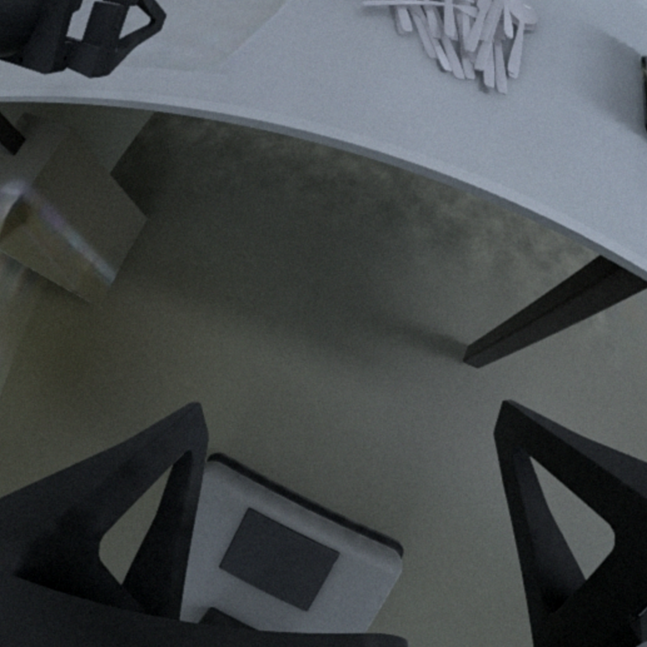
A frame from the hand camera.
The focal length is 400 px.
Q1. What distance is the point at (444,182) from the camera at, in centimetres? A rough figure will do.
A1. ~28 cm

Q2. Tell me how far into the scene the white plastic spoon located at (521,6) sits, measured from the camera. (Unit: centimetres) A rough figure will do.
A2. ~31 cm

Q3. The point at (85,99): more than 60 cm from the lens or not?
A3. no

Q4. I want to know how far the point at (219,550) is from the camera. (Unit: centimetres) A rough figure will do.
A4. ~69 cm

